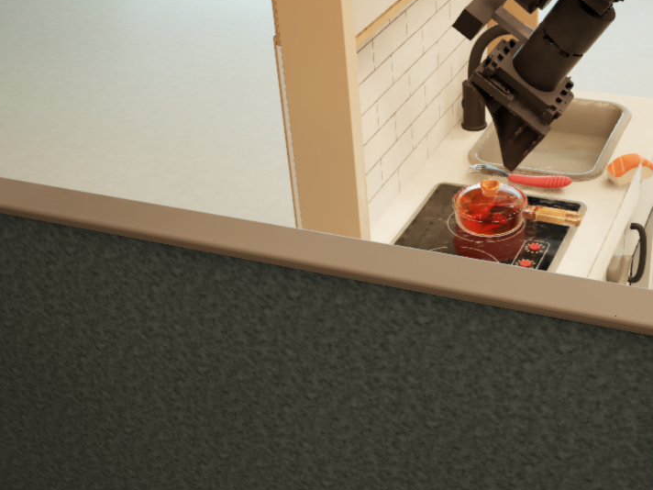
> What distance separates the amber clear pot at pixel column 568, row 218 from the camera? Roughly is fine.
Relative to the camera, the amber clear pot at pixel column 568, row 218 sits at a depth of 118 cm.
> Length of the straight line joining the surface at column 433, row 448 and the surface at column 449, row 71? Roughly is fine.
Measured in 3D, the distance from the surface at column 433, row 448 to the surface at column 449, row 71 is 71 cm.
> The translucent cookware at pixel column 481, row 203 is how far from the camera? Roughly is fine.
The depth at the translucent cookware at pixel column 481, row 203 is 121 cm.
